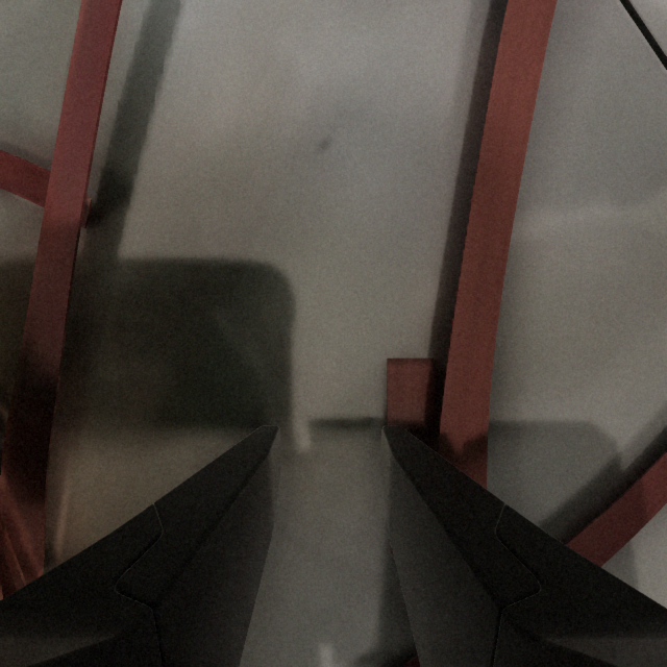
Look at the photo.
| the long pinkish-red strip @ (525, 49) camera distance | 9.6 cm |
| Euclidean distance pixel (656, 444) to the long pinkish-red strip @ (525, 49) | 10.3 cm |
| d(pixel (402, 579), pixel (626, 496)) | 6.2 cm |
